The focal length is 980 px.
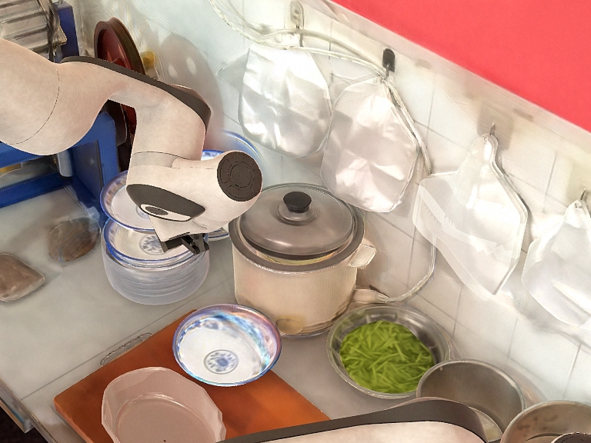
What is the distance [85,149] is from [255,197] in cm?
67.9

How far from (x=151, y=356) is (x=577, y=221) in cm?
72.8

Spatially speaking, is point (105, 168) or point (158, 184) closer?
point (158, 184)

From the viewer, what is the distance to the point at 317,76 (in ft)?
5.260

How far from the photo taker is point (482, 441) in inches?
30.11

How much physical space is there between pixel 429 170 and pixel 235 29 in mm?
437

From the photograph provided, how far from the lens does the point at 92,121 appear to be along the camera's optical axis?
3.875 ft

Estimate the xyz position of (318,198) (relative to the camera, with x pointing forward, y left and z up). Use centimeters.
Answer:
(166.9, -3.9, 3.9)

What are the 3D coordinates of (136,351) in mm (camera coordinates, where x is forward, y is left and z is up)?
(1636, 265, -217)

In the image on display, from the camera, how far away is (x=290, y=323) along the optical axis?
65.24 inches

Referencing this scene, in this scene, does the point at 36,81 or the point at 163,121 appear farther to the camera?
the point at 163,121

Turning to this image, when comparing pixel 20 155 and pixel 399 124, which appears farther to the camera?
pixel 20 155

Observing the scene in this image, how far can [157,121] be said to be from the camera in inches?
52.32

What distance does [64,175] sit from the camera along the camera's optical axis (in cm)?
199.2

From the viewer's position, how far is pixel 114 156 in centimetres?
175.8

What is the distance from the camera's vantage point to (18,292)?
1.753 m

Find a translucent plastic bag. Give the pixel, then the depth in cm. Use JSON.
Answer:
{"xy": [468, 244], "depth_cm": 142.1}

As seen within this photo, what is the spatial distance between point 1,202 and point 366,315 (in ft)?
2.545
